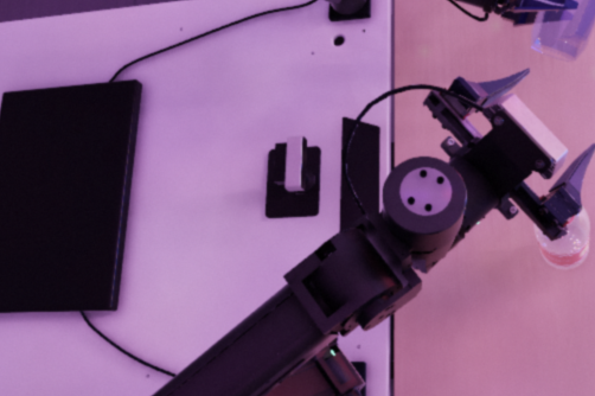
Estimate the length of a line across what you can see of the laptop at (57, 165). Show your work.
Physical size: about 37.7 cm
Endpoints: (41, 312), (66, 86)
Size in pixels = sqrt((66 - 41)^2 + (312 - 86)^2) = 227 px
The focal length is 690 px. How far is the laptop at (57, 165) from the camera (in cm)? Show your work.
Depth = focal length * physical size / size in pixels = 690 * 37.7 / 227 = 114.6 cm
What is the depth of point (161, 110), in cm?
114.9
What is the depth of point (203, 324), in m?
1.030
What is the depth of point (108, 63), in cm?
119.9
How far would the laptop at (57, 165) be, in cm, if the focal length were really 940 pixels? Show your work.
Depth = focal length * physical size / size in pixels = 940 * 37.7 / 227 = 156.1 cm
